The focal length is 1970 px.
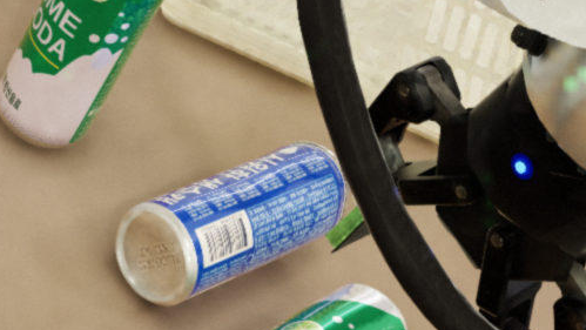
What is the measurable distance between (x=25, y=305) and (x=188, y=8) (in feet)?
0.87

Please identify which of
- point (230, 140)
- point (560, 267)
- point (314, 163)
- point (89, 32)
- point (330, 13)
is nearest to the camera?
point (330, 13)

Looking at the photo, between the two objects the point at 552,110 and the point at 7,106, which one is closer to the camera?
the point at 552,110

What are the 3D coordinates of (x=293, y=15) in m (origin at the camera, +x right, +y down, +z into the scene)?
(0.000, -0.087, 1.145)

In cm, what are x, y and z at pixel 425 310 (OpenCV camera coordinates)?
(5.0, 5.5, 74.4)

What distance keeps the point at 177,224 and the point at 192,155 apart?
0.431 ft

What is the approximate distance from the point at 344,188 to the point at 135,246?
0.13 m

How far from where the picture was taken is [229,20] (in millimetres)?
1143

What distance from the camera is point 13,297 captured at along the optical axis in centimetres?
93.8

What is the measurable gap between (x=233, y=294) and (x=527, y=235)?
0.775ft

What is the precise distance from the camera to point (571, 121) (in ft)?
2.43

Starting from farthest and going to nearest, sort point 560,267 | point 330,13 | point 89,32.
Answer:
point 89,32
point 560,267
point 330,13

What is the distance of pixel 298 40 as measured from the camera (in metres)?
1.16

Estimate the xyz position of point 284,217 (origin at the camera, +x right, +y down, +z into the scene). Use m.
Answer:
(-0.004, 0.027, 1.002)

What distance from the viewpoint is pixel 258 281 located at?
3.380 feet

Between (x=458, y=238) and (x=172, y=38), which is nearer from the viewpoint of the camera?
(x=458, y=238)

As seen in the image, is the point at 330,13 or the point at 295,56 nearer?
the point at 330,13

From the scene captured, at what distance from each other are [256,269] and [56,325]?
0.14 m

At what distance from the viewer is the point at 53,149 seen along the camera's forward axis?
1024 millimetres

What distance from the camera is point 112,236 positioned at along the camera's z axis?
39.37 inches

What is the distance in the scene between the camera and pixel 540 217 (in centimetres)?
78.5

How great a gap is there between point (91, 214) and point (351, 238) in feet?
0.55

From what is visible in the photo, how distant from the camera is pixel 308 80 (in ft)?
3.82
